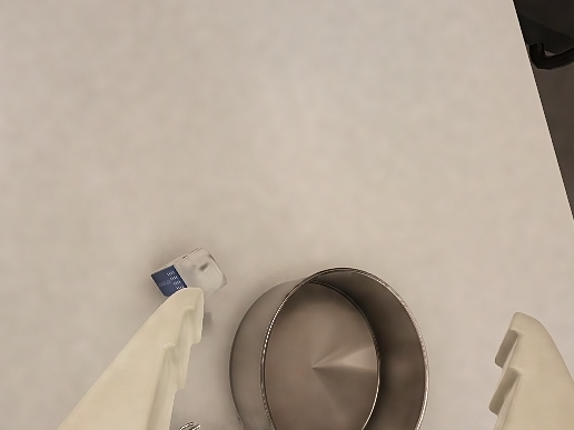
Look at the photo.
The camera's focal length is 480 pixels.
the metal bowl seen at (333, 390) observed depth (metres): 0.209
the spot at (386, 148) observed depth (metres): 0.267
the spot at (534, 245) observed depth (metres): 0.315
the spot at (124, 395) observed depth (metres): 0.075
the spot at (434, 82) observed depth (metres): 0.301
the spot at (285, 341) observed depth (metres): 0.203
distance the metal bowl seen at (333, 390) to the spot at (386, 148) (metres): 0.132
